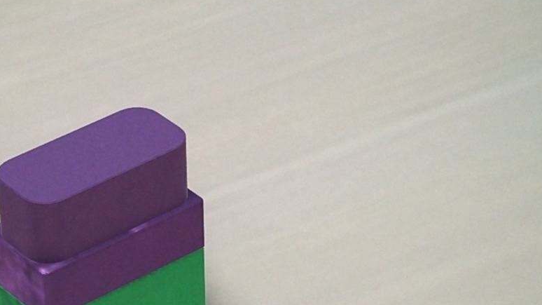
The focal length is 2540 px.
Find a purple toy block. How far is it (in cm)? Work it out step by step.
Location: (98, 191)
Opposite edges: (55, 138), (125, 284)
Size in pixels = sqrt((125 - 55)^2 + (284 - 138)^2) = 162 px
Actual size: about 5.0 cm
Depth = focal length * actual size / size in pixels = 2540 * 5.0 / 162 = 78.4 cm
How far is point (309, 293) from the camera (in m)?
0.850
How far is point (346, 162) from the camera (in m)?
0.915
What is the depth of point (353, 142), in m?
0.925
